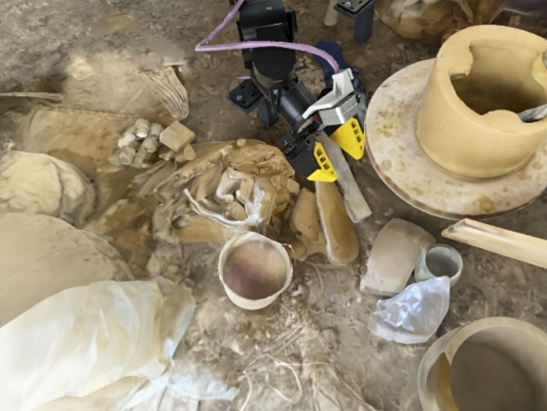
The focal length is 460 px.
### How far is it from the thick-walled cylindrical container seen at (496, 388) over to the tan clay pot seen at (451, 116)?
23.4 in

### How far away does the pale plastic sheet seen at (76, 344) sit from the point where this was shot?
33.1 in

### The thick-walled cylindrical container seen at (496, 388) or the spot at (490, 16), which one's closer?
the thick-walled cylindrical container seen at (496, 388)

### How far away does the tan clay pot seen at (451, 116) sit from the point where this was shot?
36.4 in

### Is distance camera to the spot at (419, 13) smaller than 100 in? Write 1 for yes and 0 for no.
1

